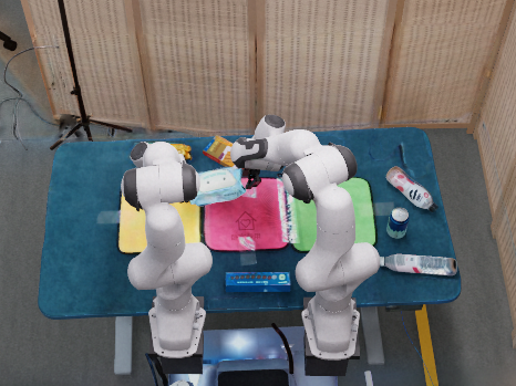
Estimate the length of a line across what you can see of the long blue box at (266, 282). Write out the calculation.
Actual span ~ 21.1 cm
Opposite edges: (226, 282), (290, 282)
Span in pixels = 290 - 226 = 64 px
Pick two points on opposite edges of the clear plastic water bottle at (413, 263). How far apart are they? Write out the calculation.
Actual span ~ 23.6 cm
Opposite edges: (384, 261), (457, 267)
Span in pixels = sqrt((457 - 384)**2 + (267 - 261)**2) = 73 px
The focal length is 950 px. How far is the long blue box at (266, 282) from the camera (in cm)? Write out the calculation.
Distance = focal length * actual span / span in pixels = 950 * 21.1 / 64 = 313.2 cm
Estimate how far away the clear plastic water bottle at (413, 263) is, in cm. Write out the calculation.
Distance = focal length * actual span / span in pixels = 950 * 23.6 / 73 = 307.1 cm
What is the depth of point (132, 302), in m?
3.195
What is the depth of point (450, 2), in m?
3.713
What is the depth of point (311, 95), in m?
4.077
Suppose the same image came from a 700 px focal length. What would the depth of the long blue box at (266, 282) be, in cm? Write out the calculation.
Distance = focal length * actual span / span in pixels = 700 * 21.1 / 64 = 230.8 cm
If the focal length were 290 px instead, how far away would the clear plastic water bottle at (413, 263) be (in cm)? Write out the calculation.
Distance = focal length * actual span / span in pixels = 290 * 23.6 / 73 = 93.8 cm
